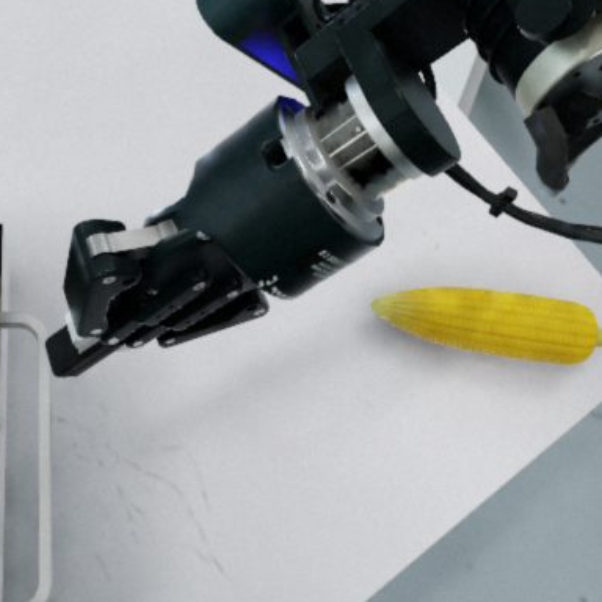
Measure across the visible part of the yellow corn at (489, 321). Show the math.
True size: about 4.9 cm
Endpoints: (485, 352), (494, 290)
Size in pixels = sqrt((494 - 485)^2 + (352 - 290)^2) = 63 px
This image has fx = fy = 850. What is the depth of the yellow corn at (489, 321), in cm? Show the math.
Depth = focal length * true size / size in pixels = 850 * 4.9 / 63 = 66.1 cm
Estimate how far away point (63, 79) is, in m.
0.727
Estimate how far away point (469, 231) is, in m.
0.739
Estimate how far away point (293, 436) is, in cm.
65.2
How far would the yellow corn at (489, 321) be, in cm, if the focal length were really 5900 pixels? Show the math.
Depth = focal length * true size / size in pixels = 5900 * 4.9 / 63 = 458.9 cm
